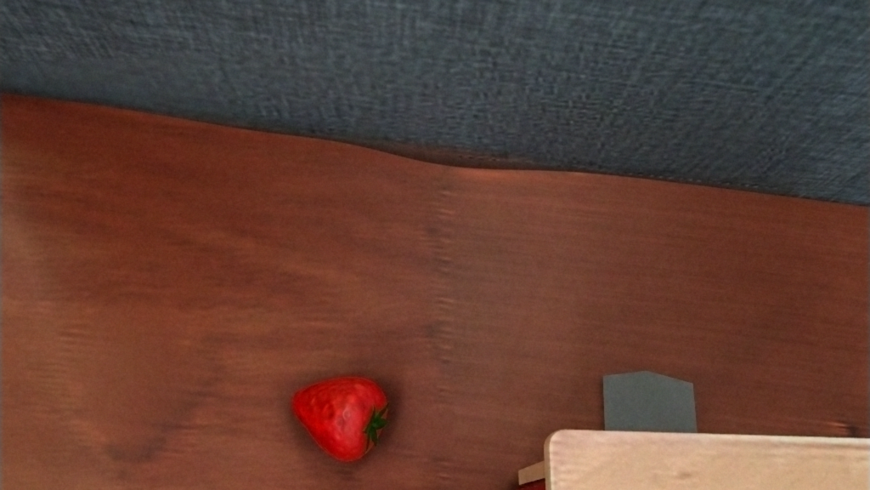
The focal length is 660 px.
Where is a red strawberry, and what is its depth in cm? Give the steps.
Position in the image: (339, 410)
Endpoints: (311, 435), (381, 389)
Span in pixels = sqrt((381 - 311)**2 + (435 - 389)**2) = 84 px
True span ~ 3.9 cm
Distance = focal length * true span / span in pixels = 660 * 3.9 / 84 = 30.6 cm
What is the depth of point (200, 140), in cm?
40.3
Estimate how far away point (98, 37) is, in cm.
34.5
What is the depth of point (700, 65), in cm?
32.0
